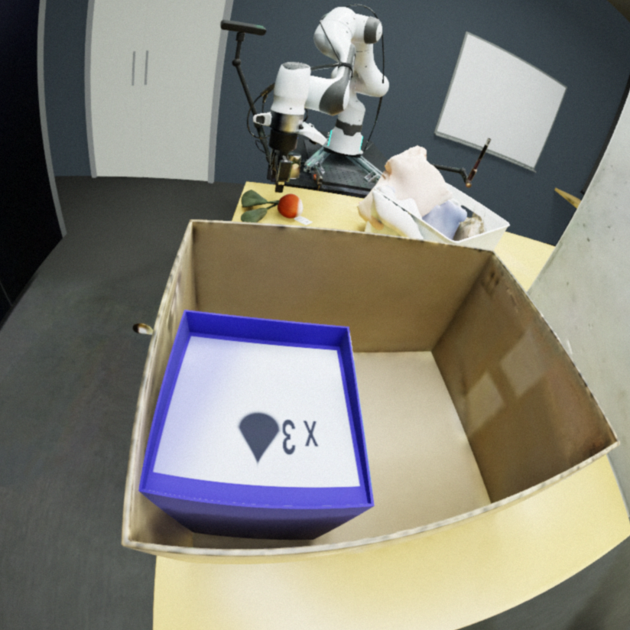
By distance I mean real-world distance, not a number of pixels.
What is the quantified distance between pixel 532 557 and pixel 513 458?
208mm

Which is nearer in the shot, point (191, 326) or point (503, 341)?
point (191, 326)

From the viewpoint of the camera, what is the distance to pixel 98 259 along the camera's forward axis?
1.704 metres

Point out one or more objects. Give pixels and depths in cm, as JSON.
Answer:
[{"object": "blue box", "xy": [245, 398], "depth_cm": 25.9}, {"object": "red toy vegetable", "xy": [289, 202], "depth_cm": 88.6}, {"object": "light pink cloth", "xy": [423, 185], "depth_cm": 79.3}]

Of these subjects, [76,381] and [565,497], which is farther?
[76,381]

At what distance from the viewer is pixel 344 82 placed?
69.3 centimetres

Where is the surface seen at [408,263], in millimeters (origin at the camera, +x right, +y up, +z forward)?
(139, 76, 467)

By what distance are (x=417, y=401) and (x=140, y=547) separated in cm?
51.0

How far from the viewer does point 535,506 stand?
1.389 feet

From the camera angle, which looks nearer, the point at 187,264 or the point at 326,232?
the point at 187,264

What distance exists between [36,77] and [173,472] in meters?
2.182

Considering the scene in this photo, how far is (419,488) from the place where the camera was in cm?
43.9

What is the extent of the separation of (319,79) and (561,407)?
881 millimetres

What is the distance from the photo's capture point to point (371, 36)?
2.519ft

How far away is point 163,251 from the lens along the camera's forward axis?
186.6 cm

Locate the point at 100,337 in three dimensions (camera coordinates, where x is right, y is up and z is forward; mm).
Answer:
(-1035, -124, 1341)

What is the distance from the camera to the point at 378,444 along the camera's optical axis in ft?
1.599

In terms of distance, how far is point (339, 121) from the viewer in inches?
48.19
